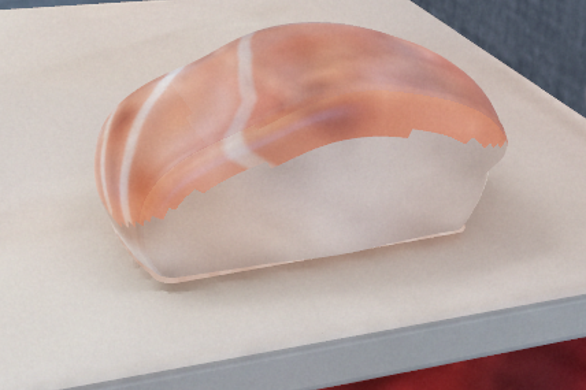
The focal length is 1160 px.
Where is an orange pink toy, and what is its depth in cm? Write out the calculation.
Pixel: (292, 167)
Opposite edges: (94, 178), (492, 106)
Size in the image = sqrt((492 - 94)^2 + (178 - 106)^2) = 404 px
Physical size ≈ 5.8 cm
Depth = focal length * physical size / size in the image = 1160 * 5.8 / 404 = 16.7 cm
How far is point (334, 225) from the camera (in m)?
0.163
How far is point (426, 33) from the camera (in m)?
0.261
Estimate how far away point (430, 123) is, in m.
0.162
